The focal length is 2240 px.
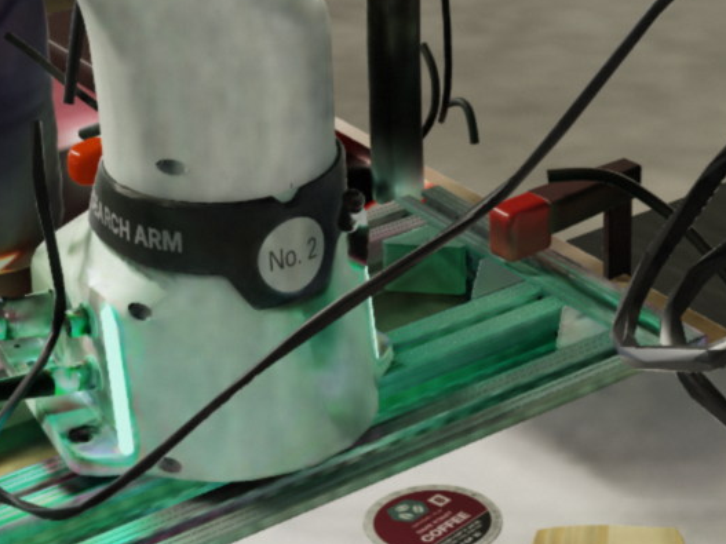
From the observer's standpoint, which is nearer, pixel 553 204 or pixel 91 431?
pixel 91 431

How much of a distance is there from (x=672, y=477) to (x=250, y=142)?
9.82 inches

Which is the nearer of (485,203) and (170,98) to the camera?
(485,203)

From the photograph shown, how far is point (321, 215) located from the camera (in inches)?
41.38

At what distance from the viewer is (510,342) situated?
122.8cm

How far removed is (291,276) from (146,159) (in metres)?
0.087

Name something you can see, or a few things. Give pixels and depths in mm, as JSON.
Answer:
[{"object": "coffee pod", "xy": [452, 521], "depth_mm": 808}]

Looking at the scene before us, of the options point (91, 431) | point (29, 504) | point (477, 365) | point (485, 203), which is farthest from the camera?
point (477, 365)

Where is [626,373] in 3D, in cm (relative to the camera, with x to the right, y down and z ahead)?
(13.9, 5.4, 118.2)

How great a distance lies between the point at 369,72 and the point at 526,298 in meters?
0.211

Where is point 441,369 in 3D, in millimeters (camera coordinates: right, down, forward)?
(42, 53, 1204)

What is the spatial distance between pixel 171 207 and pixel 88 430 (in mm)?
144

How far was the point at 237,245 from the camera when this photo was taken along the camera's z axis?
103.1 centimetres

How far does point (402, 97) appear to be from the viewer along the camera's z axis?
1387mm

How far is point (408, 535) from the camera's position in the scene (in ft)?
2.628

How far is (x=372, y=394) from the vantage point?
112.6 centimetres

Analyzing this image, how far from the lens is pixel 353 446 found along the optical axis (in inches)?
44.04

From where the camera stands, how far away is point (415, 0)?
1365mm
